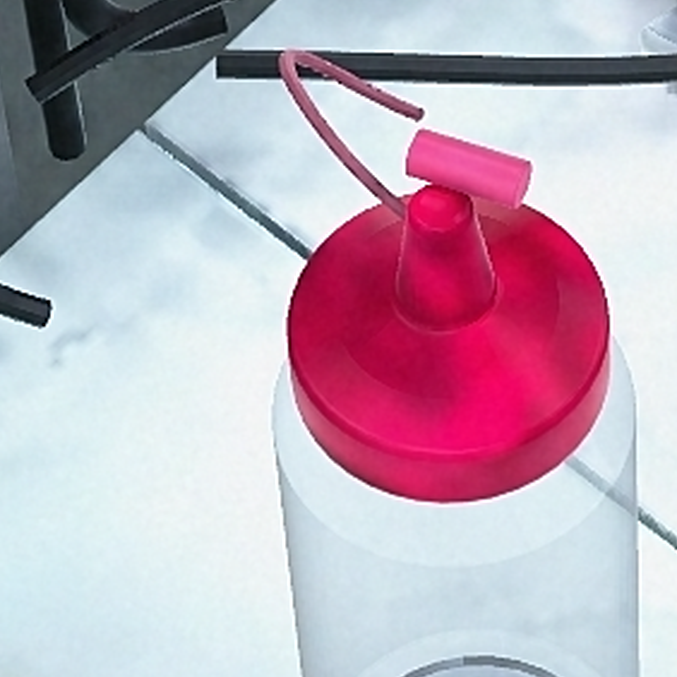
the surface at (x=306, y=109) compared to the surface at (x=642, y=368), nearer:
The surface at (x=306, y=109)
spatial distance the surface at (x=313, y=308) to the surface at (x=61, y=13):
194mm
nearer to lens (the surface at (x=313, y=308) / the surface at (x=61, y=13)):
The surface at (x=313, y=308)
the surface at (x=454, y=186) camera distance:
871mm
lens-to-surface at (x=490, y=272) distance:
886mm
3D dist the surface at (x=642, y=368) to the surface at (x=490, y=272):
205mm
